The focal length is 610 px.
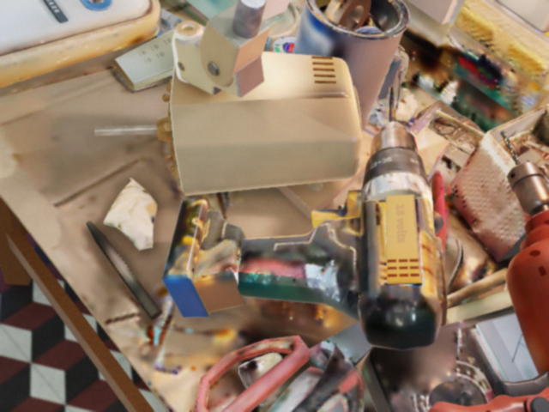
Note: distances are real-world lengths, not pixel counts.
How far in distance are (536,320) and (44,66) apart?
0.507m

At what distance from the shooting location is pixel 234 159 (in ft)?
1.685

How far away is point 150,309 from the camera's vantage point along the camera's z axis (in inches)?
18.86

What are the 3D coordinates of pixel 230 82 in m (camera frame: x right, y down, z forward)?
(-0.033, -0.091, 0.447)

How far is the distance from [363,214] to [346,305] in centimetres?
7.4

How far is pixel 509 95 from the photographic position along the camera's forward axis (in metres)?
0.645

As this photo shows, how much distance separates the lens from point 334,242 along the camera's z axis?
1.484ft

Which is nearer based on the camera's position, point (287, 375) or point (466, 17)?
point (287, 375)

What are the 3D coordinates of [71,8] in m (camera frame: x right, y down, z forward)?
(-0.212, -0.206, 0.633)

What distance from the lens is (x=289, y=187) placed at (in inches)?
22.75

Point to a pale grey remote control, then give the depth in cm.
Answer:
(142,70), 64.9 cm

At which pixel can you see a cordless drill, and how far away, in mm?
(377, 275), 418 mm

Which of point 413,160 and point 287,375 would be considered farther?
point 413,160

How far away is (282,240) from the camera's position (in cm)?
46.3

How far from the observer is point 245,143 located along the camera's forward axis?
502mm

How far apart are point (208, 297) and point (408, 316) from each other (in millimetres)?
153

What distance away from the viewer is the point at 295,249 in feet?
1.492

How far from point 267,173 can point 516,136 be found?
0.253 metres

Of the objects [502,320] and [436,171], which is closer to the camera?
[502,320]

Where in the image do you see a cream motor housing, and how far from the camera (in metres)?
(308, 129), 0.499 metres
